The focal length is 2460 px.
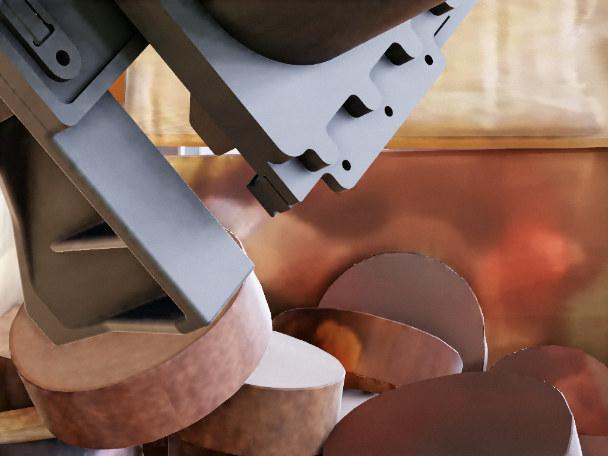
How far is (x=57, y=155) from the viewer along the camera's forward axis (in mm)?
499

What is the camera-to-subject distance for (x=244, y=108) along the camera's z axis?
0.502 metres

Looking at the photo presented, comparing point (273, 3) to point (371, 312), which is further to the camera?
point (371, 312)

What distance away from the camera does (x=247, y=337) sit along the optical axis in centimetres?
59.8

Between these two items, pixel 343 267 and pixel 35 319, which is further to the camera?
pixel 343 267

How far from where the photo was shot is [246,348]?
1.963 feet

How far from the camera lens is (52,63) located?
494mm

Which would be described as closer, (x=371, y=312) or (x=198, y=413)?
(x=198, y=413)

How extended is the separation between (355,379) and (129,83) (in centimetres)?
14.6

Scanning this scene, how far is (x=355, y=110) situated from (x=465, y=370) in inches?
8.59

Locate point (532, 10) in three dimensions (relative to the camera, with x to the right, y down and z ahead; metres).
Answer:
(0.075, -0.071, 0.805)

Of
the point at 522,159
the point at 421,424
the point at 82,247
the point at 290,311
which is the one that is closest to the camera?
the point at 82,247

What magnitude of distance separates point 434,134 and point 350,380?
0.098 metres

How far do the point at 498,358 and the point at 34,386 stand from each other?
0.687ft

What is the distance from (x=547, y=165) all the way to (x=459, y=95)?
37mm

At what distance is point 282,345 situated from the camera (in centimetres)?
64.9

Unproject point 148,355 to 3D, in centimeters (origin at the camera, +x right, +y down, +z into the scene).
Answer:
(-3.7, 3.0, 58.8)

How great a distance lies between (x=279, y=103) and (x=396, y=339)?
0.185 m

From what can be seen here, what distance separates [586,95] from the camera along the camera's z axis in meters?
0.757

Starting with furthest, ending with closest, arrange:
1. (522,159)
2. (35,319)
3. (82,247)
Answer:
1. (522,159)
2. (35,319)
3. (82,247)

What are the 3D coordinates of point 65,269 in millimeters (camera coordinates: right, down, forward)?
(-54, 9, 555)

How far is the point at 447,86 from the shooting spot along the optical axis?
76.7 centimetres

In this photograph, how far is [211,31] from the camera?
0.501m
